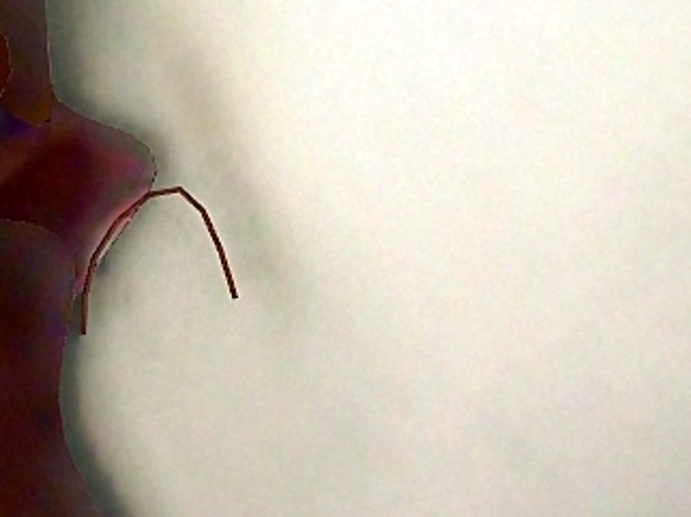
What's the depth to the spot at column 327, row 267?
Answer:
Close to 20.2 cm.
How far is the spot at column 297, row 209 located from the spot at column 41, row 269?
Answer:
Somewhere around 3.1 cm.
I want to know how far the spot at column 638, row 48 is from the camera.
Answer:
20.1 cm.
How far is the spot at column 520, row 155 located from the spot at column 24, row 37?
Answer:
Looks like 6.1 cm.
what is distance of the spot at column 526, row 125 to the camera
Answer:
It's about 20.1 cm away.
If I drew a straight line from the spot at column 638, row 48 to the spot at column 526, row 125, how long would it be?
Answer:
The distance is about 1.7 cm.
Depth of the spot at column 297, row 209 from the viewer?
Answer:
I'd estimate 20.2 cm.
Please report the distance between the lens and the spot at column 24, row 37.
Answer:
Close to 19.0 cm.
